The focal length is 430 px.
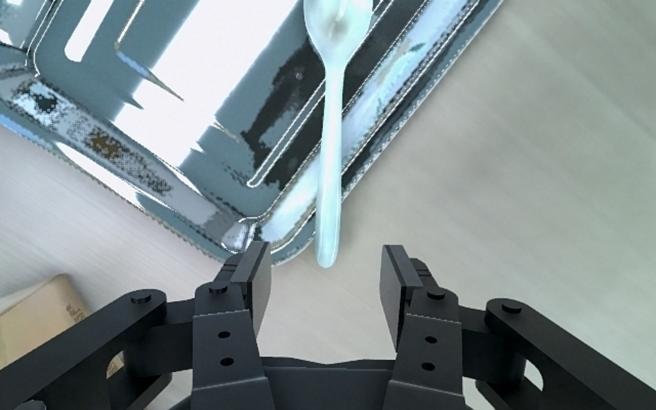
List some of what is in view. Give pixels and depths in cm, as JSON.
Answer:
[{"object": "white spoon", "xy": [329, 16], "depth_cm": 20.0}]

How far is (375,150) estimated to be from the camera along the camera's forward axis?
0.200m

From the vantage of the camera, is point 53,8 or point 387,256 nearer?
point 387,256

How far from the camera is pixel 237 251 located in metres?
0.217

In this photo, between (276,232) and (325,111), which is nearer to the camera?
(325,111)

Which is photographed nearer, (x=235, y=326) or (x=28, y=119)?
(x=235, y=326)

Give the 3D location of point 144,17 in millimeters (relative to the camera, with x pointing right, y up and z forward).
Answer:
(-87, 88, 201)

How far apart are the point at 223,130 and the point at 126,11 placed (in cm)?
7.0

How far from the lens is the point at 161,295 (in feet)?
0.364

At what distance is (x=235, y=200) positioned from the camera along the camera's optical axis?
0.225m

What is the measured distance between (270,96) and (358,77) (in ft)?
0.146

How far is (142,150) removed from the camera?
0.711 feet

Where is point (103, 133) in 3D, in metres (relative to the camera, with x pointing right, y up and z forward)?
(-0.111, 0.035, 0.211)

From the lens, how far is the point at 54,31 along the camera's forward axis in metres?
0.202

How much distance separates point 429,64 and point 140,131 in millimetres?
145

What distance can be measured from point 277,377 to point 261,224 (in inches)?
5.80

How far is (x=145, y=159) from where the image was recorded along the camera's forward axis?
0.216 m

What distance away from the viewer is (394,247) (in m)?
0.152
